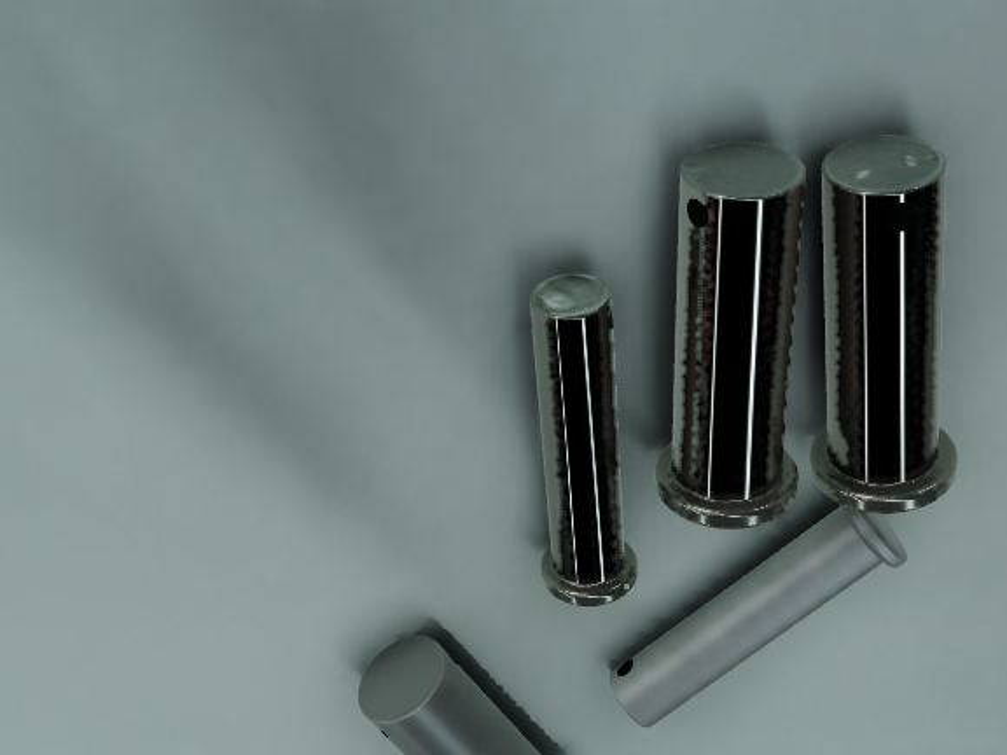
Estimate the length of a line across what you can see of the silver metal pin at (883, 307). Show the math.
Physical span ≈ 6.8 cm
Edge pixels: (883, 135), (883, 513)
Apparent span = 513 - 135 = 378 px
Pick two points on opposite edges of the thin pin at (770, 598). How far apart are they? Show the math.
Physical span ≈ 6.5 cm
Edge pixels: (617, 697), (888, 523)
Apparent span = √((888 - 617)² + (697 - 523)²) = 322 px
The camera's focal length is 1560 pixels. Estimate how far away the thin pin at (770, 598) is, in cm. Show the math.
Depth = focal length · physical span / apparent span = 1560 · 6.5 / 322 = 31.5 cm
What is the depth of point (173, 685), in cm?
30.0
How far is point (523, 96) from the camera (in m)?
0.241
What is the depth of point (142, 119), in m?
0.229
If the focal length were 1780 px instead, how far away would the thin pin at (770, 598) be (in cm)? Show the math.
Depth = focal length · physical span / apparent span = 1780 · 6.5 / 322 = 35.9 cm
